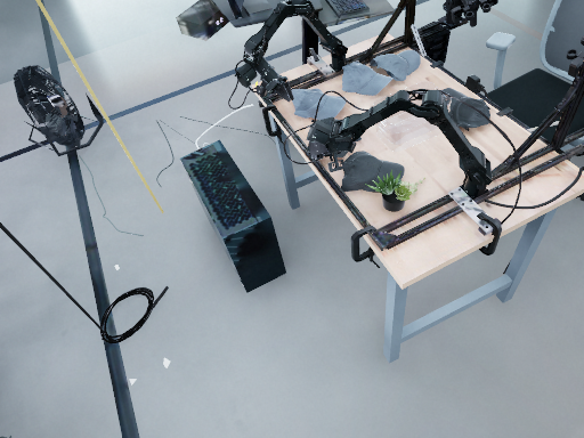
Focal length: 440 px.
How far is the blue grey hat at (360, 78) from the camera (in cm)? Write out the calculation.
Real size ≈ 20.3 cm
Opposite edges: (342, 75), (388, 83)
Size in the image = √((388 - 342)² + (83 - 75)²) = 47 px
Distance from the camera = focal length × real size / size in the image = 440 × 20.3 / 47 = 190.0 cm
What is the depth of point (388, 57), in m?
1.89
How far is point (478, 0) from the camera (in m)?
1.84
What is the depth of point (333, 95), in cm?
189.0
